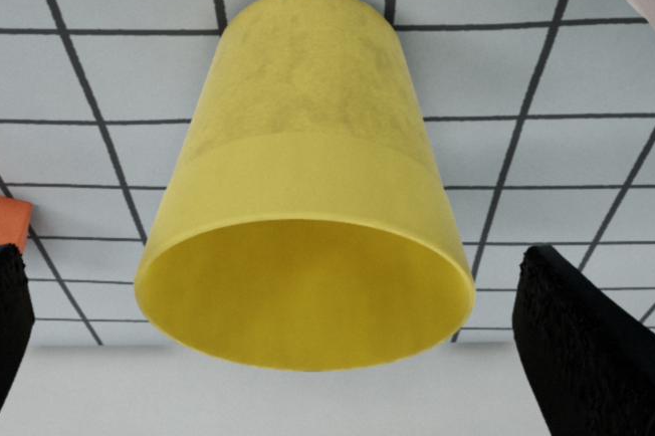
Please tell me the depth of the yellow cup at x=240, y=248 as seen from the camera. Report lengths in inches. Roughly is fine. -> 8 inches
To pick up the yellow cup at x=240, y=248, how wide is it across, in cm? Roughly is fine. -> 7 centimeters
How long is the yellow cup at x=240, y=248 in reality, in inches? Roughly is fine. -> 4 inches
